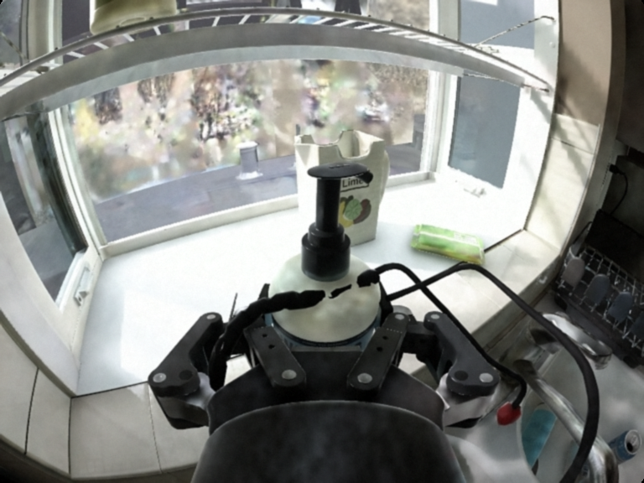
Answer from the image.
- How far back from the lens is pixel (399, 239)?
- roughly 48.2 cm
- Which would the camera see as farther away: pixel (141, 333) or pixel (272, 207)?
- pixel (272, 207)
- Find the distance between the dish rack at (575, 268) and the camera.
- roughly 34.8 cm
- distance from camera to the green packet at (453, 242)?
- roughly 44.1 cm
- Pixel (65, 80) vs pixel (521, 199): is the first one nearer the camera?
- yes
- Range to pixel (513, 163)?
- roughly 50.5 cm
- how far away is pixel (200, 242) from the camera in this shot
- roughly 48.1 cm
